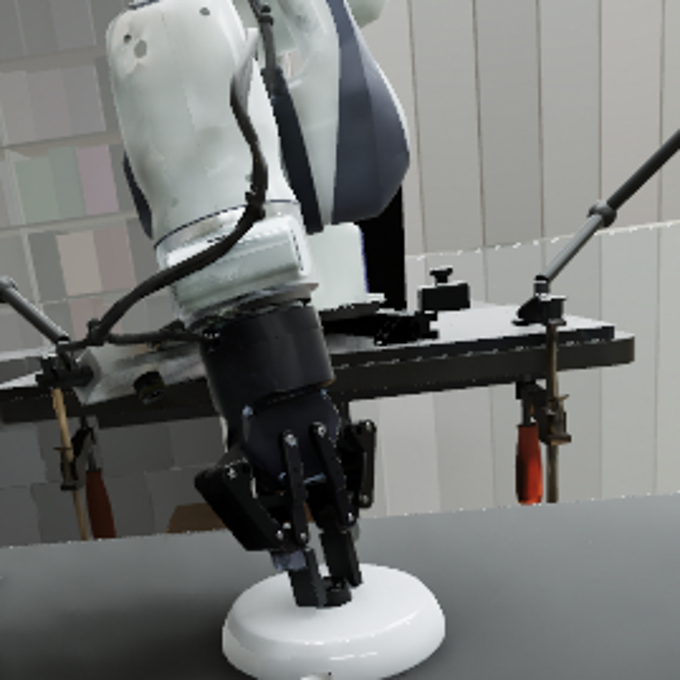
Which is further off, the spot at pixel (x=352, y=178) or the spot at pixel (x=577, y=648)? spot at pixel (x=352, y=178)
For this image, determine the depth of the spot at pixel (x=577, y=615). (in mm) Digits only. 479
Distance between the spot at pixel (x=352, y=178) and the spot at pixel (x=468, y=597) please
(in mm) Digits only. 282
